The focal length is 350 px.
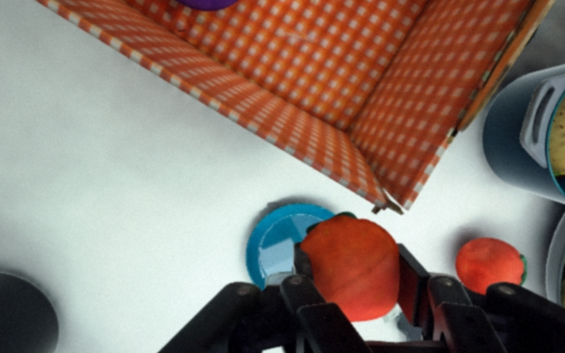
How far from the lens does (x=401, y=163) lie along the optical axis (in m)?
0.195

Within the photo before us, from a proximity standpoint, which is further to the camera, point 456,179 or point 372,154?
point 456,179

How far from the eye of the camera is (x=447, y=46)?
20.5 cm

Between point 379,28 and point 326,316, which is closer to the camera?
point 326,316

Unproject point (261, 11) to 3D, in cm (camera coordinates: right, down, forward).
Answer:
(-1.5, -11.8, 25.0)

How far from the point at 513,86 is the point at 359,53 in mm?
144

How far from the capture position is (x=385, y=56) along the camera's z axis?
0.253 m

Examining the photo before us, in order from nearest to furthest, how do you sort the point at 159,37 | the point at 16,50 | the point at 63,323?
the point at 159,37 → the point at 16,50 → the point at 63,323

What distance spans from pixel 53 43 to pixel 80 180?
111 mm

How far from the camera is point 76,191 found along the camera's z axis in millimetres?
300

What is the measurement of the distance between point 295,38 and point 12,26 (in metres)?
0.224

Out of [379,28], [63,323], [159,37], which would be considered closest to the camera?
[159,37]

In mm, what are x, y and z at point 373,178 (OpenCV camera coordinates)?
(51, 1, 194)

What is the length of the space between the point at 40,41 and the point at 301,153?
0.817 feet

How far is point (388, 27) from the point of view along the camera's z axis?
0.824ft

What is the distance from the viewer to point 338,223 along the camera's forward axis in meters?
0.151

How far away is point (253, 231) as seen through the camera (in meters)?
0.302

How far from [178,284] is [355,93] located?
228 millimetres

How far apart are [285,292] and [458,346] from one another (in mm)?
53

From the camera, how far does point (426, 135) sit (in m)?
0.187

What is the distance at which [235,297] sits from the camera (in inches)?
4.39

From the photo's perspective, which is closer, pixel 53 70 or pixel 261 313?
pixel 261 313

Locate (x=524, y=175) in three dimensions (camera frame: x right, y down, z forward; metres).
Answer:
(0.189, -0.001, 0.268)
